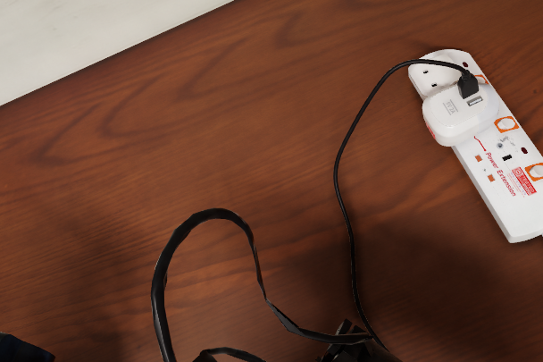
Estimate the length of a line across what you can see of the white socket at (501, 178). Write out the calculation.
Actual size ≈ 6.7 cm
Opposite edges: (479, 194), (539, 152)
Size in pixels = √((539 − 479)² + (194 − 152)²) = 73 px
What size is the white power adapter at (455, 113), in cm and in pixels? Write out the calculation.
Actual size ≈ 6.9 cm
Opposite edges: (427, 127), (497, 93)
Size in pixels = √((497 − 427)² + (127 − 93)²) = 78 px
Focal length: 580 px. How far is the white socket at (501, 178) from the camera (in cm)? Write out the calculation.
Distance = focal length × actual size / size in pixels = 580 × 6.7 / 73 = 53.2 cm
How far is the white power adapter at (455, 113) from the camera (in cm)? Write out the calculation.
Distance = focal length × actual size / size in pixels = 580 × 6.9 / 78 = 51.3 cm
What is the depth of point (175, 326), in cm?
56.6
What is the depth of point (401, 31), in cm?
65.6
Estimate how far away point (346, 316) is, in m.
0.53
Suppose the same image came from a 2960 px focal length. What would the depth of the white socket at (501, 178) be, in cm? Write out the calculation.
Distance = focal length × actual size / size in pixels = 2960 × 6.7 / 73 = 271.7 cm
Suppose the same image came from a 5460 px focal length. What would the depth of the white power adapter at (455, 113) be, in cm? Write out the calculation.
Distance = focal length × actual size / size in pixels = 5460 × 6.9 / 78 = 483.0 cm
